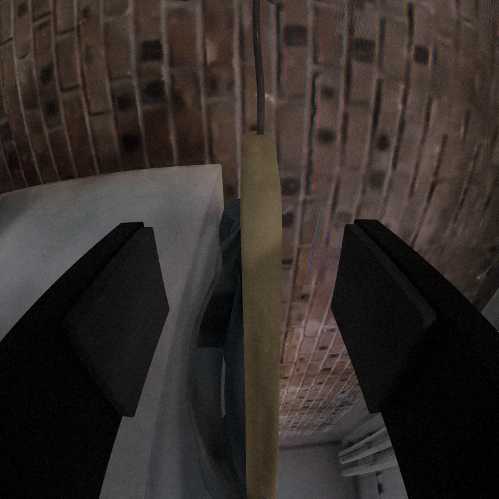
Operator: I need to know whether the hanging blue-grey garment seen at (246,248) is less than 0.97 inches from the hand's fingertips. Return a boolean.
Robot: true
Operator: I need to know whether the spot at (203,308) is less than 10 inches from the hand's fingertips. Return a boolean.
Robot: true
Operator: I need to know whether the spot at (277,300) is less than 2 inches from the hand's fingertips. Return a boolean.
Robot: true
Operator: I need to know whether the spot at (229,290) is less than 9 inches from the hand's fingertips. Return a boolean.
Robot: true
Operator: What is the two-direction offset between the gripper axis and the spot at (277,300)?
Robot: 0.4 inches right, 0.7 inches down
